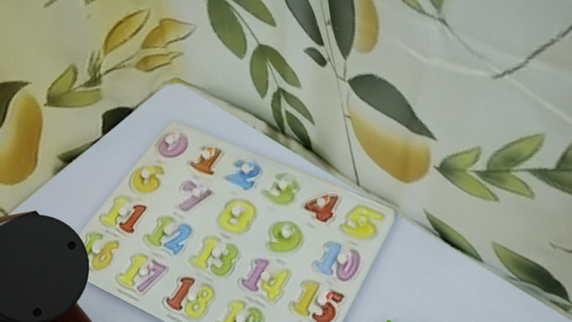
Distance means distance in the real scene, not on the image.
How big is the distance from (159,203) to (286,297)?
0.587ft

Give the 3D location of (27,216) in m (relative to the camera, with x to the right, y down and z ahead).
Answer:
(-0.142, 0.030, 0.372)

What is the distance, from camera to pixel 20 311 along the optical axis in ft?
1.190

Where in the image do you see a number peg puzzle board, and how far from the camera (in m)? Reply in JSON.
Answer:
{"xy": [254, 246], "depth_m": 0.692}

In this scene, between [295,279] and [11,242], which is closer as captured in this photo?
[11,242]

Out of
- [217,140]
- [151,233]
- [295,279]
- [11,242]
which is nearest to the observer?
[11,242]

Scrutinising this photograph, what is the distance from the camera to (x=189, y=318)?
0.650m

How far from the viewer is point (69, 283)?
0.378 meters

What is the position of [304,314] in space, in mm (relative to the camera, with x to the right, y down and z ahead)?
(17, 145, 644)

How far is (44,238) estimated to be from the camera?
37.4cm

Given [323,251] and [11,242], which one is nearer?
[11,242]

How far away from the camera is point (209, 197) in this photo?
733 mm

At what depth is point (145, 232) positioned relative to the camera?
71.2 cm

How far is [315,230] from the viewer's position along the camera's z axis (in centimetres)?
69.9

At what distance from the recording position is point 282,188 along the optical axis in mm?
724

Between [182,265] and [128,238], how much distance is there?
69 millimetres

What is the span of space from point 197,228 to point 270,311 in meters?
0.123
